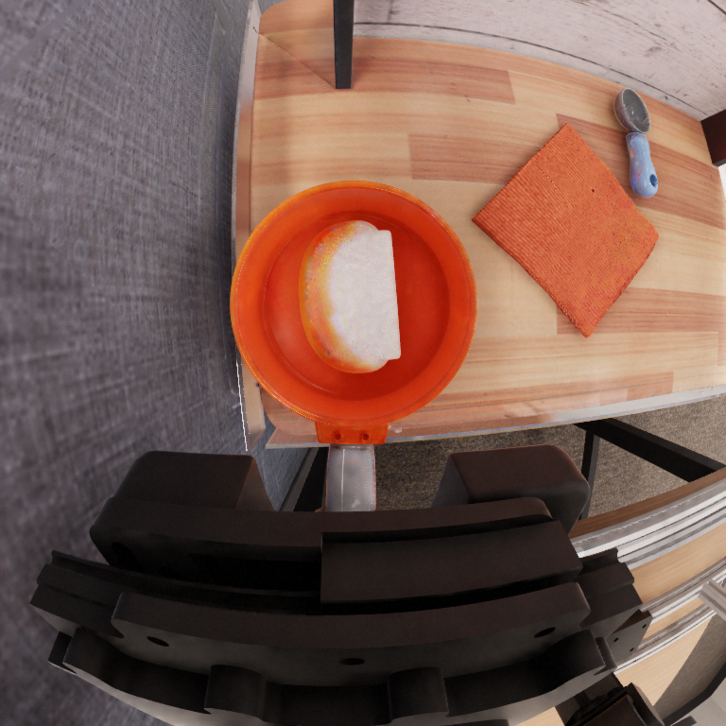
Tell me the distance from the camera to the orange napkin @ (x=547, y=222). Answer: Somewhere near 187 millimeters.
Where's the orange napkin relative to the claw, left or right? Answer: It's right for the orange napkin.
